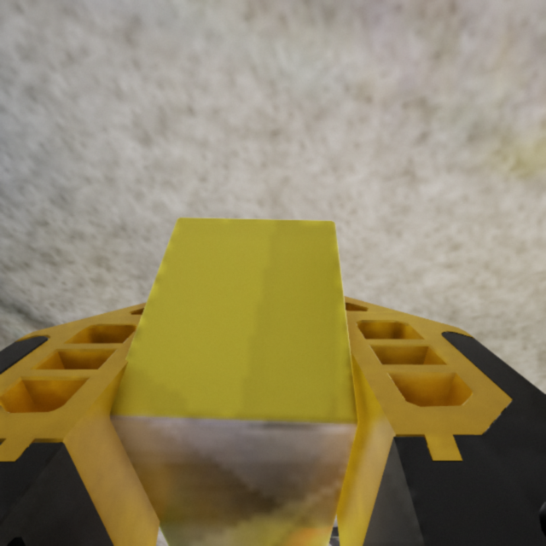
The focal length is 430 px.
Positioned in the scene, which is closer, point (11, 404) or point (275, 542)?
point (11, 404)

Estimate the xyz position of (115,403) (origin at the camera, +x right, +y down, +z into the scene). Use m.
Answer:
(-0.025, 0.021, 0.068)

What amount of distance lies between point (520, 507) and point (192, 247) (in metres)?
0.075

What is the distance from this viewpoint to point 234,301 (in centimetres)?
8.5

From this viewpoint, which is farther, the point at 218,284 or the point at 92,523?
the point at 218,284

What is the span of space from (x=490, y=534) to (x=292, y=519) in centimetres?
5.7

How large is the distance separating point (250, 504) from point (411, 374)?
4.4cm

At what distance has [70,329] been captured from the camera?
0.291ft

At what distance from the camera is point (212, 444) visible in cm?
7.1

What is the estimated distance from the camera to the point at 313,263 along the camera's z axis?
94mm

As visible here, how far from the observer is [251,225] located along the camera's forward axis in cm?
10.5

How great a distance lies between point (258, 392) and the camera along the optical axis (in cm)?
7.0

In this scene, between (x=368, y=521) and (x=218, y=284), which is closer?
(x=368, y=521)

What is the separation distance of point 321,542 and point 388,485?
5.6 centimetres

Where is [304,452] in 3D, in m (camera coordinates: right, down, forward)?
(0.005, 0.030, 0.072)

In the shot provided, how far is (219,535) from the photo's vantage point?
100mm

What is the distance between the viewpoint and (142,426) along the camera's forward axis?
2.69 inches
